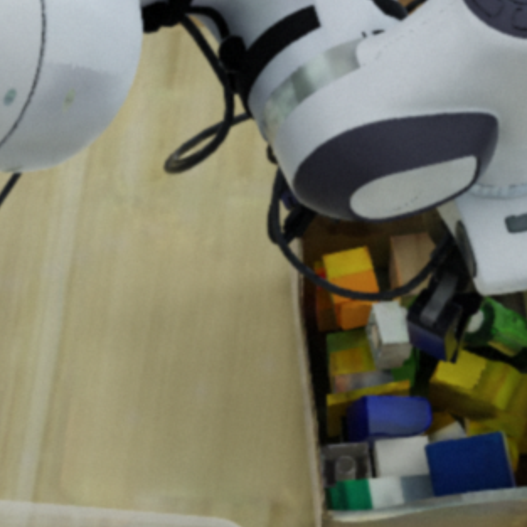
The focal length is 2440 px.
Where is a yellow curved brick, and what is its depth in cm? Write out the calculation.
Pixel: (460, 389)
Edges: (476, 422), (499, 362)
Size in the image = √((499 - 476)² + (422 - 362)²) = 64 px
True size ≈ 4.2 cm
Depth = focal length · true size / size in the image = 2440 · 4.2 / 64 = 160.1 cm
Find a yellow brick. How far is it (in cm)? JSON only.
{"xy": [340, 359], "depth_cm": 161.5}
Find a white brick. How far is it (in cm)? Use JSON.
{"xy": [379, 325], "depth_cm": 157.9}
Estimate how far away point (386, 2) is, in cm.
129.2
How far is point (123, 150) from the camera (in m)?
1.737
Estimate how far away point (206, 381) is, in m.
1.650
